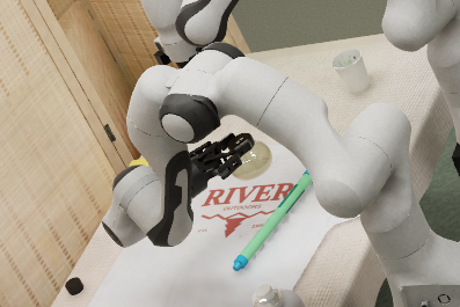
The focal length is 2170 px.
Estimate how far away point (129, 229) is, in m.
4.33
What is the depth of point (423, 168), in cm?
458.4
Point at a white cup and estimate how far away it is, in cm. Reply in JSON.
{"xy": [343, 61], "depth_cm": 483.3}
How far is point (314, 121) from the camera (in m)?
3.88
